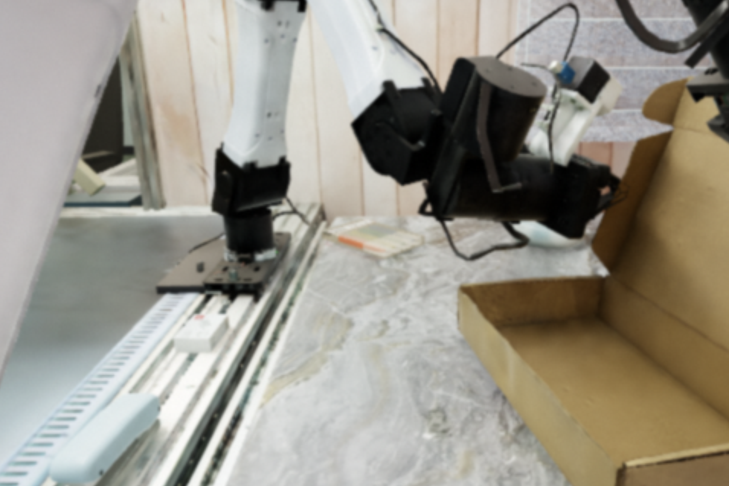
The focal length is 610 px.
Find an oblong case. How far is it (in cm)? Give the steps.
Location: (134, 422)
Endpoints: (78, 432), (129, 469)
Apparent span = sqrt((129 - 78)**2 + (469 - 432)**2) = 63 px
Actual span ~ 4.6 cm
Distance = focal length * actual span / apparent span = 610 * 4.6 / 63 = 44.5 cm
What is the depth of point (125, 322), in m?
0.664
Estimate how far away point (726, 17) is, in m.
0.299
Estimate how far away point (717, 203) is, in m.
0.519
